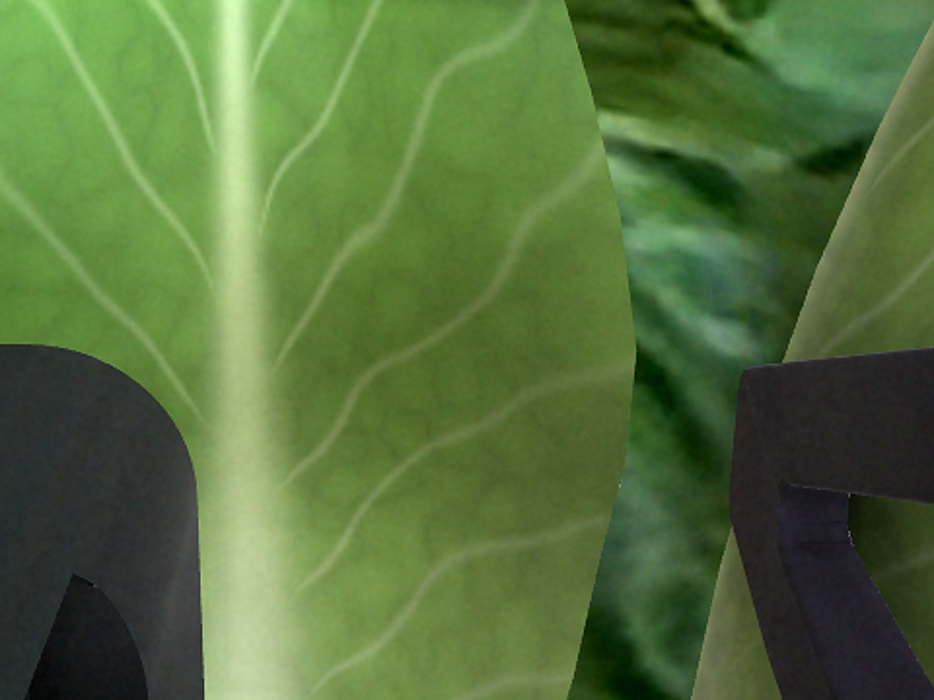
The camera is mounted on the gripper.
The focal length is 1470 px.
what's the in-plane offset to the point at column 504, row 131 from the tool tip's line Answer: right by 2.4 cm; up by 2.6 cm
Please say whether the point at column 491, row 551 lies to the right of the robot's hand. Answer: yes
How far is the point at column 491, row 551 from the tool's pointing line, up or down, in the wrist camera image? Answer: down by 1.9 cm
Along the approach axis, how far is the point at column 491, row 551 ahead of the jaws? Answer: roughly 1.5 cm
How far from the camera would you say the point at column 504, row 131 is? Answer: roughly 13.8 cm
